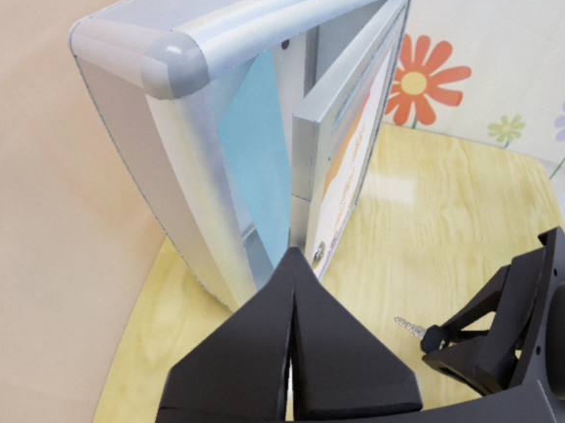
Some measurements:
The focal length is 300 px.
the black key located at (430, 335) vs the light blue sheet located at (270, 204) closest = black key
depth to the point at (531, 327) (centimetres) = 8.6
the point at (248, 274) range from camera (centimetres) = 16.8
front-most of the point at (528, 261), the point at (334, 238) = point at (528, 261)
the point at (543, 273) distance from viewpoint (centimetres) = 9.8
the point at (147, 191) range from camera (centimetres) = 15.4
